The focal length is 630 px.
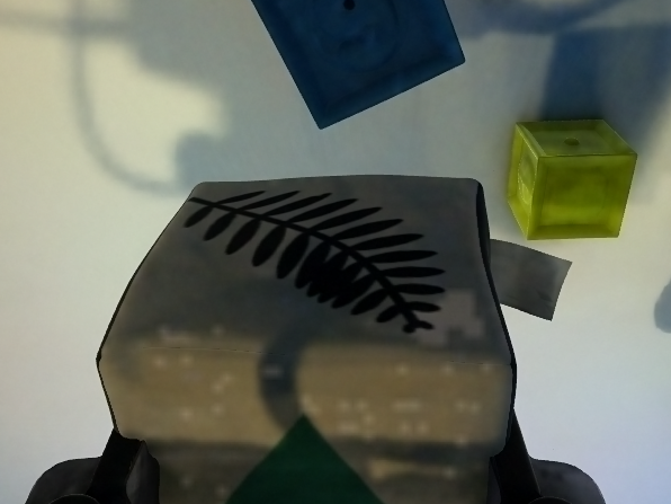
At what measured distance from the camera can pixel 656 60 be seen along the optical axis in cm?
36.2

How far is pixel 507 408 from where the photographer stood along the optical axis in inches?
4.55

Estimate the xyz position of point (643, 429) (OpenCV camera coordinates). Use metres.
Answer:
(0.262, 0.150, 0.529)

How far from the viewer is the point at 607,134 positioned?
365mm

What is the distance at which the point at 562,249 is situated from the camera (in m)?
0.433

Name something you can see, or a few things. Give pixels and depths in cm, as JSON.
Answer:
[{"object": "yellow-green block", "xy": [590, 179], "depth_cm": 34.8}]

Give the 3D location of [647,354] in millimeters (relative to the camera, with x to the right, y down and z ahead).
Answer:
(243, 80, 484)

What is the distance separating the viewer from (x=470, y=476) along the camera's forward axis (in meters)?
0.121

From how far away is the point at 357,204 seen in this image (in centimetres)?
15.8

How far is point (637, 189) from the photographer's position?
16.05 inches

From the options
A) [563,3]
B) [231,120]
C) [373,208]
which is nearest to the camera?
[373,208]

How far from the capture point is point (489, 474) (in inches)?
4.77

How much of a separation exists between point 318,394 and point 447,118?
0.299 metres

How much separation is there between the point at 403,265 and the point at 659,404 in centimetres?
47.1

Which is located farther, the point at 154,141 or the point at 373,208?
the point at 154,141

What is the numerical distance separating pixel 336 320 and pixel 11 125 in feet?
1.140

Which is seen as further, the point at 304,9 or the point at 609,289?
the point at 609,289
